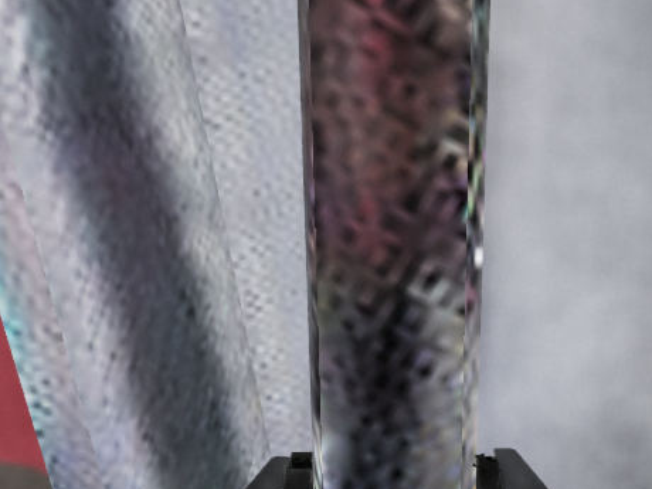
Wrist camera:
camera-nearest of point <209, 401> and point <484, 38>:
point <484, 38>
point <102, 121> vs point <465, 393> farther:
point <102, 121>
greater camera distance (point <381, 377>, point <193, 241>):
point <193, 241>
